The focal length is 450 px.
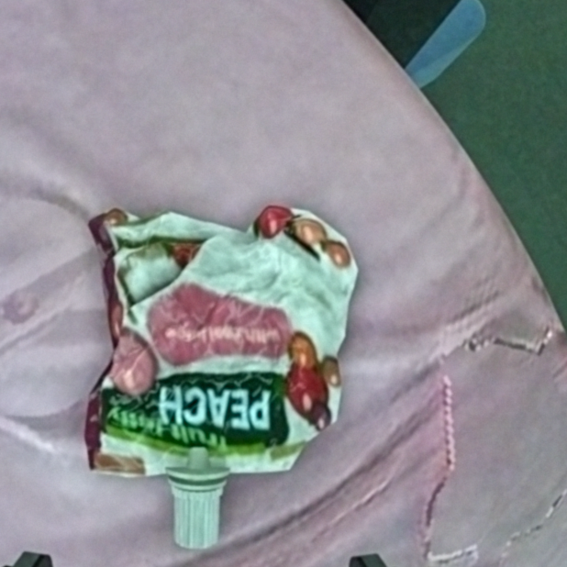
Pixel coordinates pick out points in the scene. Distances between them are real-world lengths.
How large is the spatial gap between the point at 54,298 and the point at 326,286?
10.3 centimetres

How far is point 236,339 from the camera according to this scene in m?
0.147

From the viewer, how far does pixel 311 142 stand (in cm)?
17.7

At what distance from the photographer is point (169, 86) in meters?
0.169

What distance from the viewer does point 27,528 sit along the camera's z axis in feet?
0.488

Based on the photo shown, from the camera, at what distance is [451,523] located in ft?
0.594

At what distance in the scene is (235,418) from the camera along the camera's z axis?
14.4 cm

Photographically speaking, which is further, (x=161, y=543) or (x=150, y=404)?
(x=161, y=543)

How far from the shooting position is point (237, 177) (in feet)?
0.562

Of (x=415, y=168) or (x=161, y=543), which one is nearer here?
(x=161, y=543)

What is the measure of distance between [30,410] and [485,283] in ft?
0.658

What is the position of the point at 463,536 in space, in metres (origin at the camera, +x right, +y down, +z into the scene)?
(0.092, 0.119, 0.182)

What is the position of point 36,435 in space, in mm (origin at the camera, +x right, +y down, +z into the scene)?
(-96, 61, 150)

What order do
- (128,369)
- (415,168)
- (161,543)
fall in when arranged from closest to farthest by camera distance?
(128,369)
(161,543)
(415,168)

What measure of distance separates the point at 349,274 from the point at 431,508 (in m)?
0.115

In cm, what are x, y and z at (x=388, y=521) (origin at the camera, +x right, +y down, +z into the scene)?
(5.0, 10.3, 17.6)

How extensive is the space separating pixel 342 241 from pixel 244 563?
0.450 feet

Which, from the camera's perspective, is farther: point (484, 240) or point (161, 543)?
point (484, 240)

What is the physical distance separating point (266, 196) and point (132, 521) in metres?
0.143

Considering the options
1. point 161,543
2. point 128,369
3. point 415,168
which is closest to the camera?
point 128,369

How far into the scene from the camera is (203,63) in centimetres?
17.2

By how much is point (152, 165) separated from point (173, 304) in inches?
2.37

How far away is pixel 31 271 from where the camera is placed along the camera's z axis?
156 millimetres
